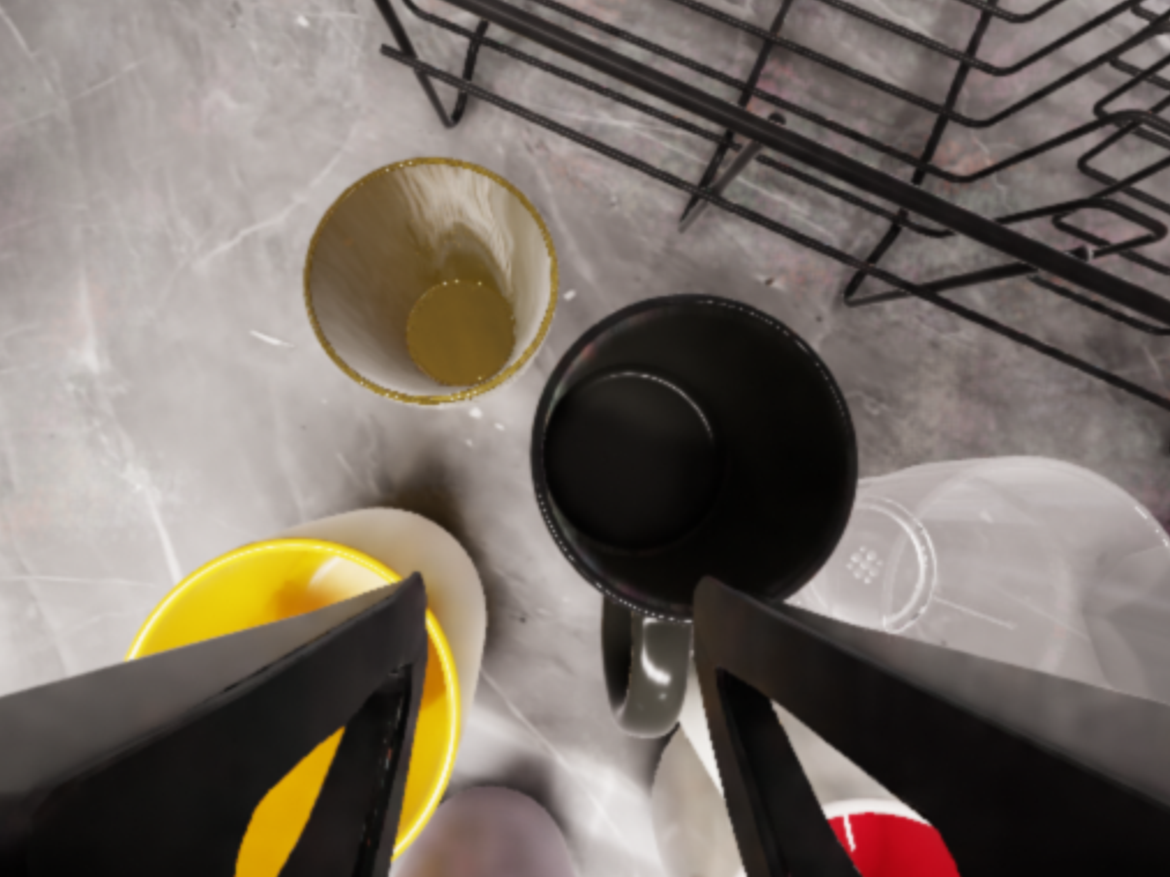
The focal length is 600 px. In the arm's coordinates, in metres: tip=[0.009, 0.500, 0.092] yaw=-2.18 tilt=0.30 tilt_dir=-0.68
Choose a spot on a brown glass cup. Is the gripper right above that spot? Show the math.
Brown glass cup: at (417, 315)
Where the gripper would land: (542, 520)
Error right in the image ≈ -0.053 m
Error up in the image ≈ 0.084 m
Image right, in the arm's axes = (cos(yaw), sin(yaw)) = (cos(-2.18), sin(-2.18)) = (-0.572, -0.820)
Image up, in the arm's axes = (-sin(yaw), cos(yaw)) = (0.820, -0.572)
Move = error right × image right + error up × image up = -0.053 × (-0.572, -0.820) + 0.084 × (0.820, -0.572) = (0.099, -0.005) m
Goal = tip + move = (0.009, 0.500) + (0.099, -0.005) = (0.108, 0.495) m
Length of the move = √(0.099² + (-0.005)²) = 0.099 m
Lined up (within 0.02 m)? 0.099 ≥ 0.02, so no
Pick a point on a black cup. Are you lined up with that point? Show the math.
Black cup: at (708, 389)
Where the gripper would land: (542, 520)
Error right in the image ≈ 0.062 m
Error up in the image ≈ 0.051 m
Image right, in the arm's axes = (cos(yaw), sin(yaw)) = (cos(-2.18), sin(-2.18)) = (-0.572, -0.820)
Image up, in the arm's axes = (-sin(yaw), cos(yaw)) = (0.820, -0.572)
Move = error right × image right + error up × image up = 0.062 × (-0.572, -0.820) + 0.051 × (0.820, -0.572) = (0.006, -0.080) m
Goal = tip + move = (0.009, 0.500) + (0.006, -0.080) = (0.015, 0.420) m
Length of the move = √(0.006² + (-0.080)²) = 0.080 m
Lined up (within 0.02 m)? 0.080 ≥ 0.02, so no
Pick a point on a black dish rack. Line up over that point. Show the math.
Black dish rack: at (495, 10)
Where the gripper would land: (542, 520)
Error right in the image ≈ -0.014 m
Error up in the image ≈ 0.129 m
Image right, in the arm's axes = (cos(yaw), sin(yaw)) = (cos(-2.18), sin(-2.18)) = (-0.572, -0.820)
Image up, in the arm's axes = (-sin(yaw), cos(yaw)) = (0.820, -0.572)
Move = error right × image right + error up × image up = -0.014 × (-0.572, -0.820) + 0.129 × (0.820, -0.572) = (0.114, -0.062) m
Goal = tip + move = (0.009, 0.500) + (0.114, -0.062) = (0.123, 0.438) m
Length of the move = √(0.114² + (-0.062)²) = 0.130 m
Lined up before the move (within 0.02 m)? 0.130 ≥ 0.02, so no
